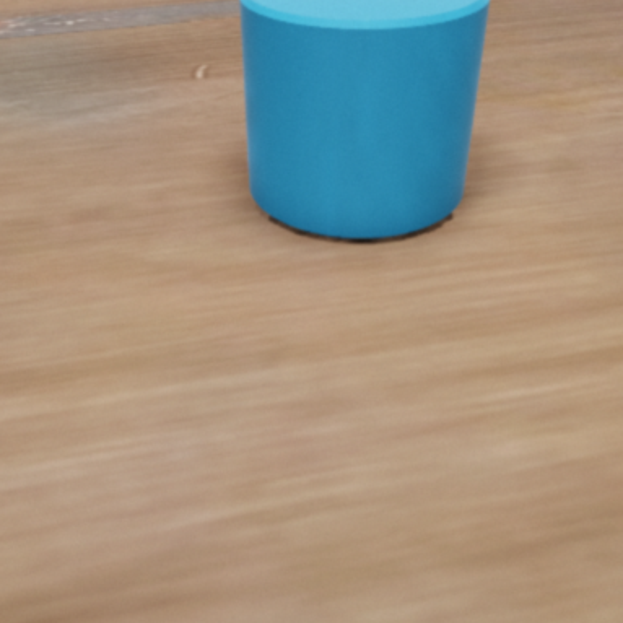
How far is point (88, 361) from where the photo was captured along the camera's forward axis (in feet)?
0.35

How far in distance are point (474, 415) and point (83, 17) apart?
212 millimetres

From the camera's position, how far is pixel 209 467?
9.1 centimetres

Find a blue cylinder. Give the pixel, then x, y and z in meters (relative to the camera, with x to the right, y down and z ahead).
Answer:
[381,166], at (0.012, -0.024, 0.121)

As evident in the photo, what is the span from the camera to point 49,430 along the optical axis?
0.10 metres

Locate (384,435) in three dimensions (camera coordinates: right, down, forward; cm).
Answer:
(0.9, 1.6, 9.5)

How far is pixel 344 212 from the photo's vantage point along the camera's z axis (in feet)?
0.41

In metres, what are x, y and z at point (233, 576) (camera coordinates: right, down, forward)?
(-0.008, 0.028, 0.079)

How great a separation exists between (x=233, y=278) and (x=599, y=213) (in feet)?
0.23

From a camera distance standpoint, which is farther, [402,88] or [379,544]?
[402,88]

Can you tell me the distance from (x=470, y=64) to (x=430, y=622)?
0.09m

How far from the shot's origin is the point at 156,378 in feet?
0.34

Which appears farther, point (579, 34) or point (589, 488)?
point (579, 34)

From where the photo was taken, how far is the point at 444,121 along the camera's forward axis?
0.12 metres

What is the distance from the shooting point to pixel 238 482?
0.292ft

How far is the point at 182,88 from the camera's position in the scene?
0.19 m

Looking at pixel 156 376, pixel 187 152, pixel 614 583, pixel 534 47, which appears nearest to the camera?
pixel 614 583

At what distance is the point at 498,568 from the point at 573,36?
19.0 centimetres
